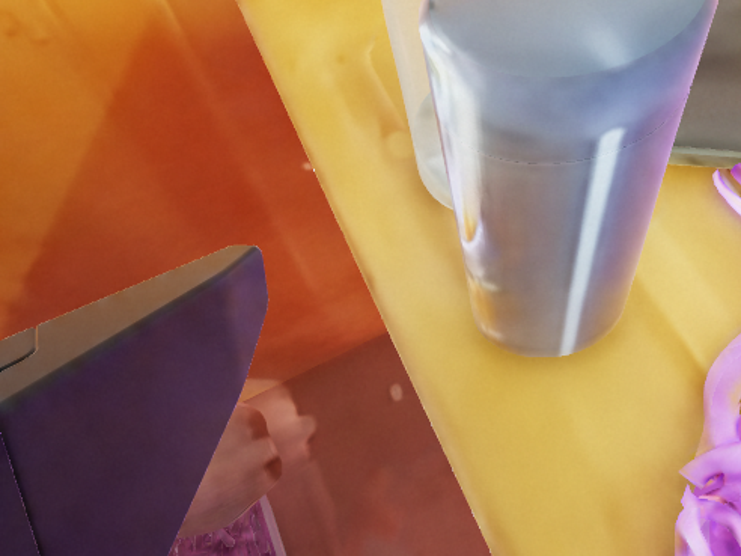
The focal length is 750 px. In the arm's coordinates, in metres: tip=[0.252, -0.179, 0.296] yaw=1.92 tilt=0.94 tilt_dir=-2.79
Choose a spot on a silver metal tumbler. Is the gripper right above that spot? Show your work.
Silver metal tumbler: pixel (544, 291)
Going straight down, the gripper lands at: (534, 511)
Error right in the picture: about 0.003 m
Error up in the picture: about 0.057 m
Picture right, in the arm's axes = (cos(yaw), sin(yaw)) = (cos(1.92), sin(1.92)) = (-0.342, 0.940)
Picture up, in the arm's axes = (-sin(yaw), cos(yaw)) = (-0.940, -0.342)
Move = error right * picture right + error up * picture up = 0.003 * (-0.342, 0.940) + 0.057 * (-0.940, -0.342) = (-0.055, -0.017) m
New position = tip + move = (0.252, -0.179) + (-0.055, -0.017) = (0.197, -0.196) m
Length of the move = sqrt((-0.055)^2 + (-0.017)^2) = 0.058 m
Lined up (within 0.02 m)? 0.058 >= 0.02, so no
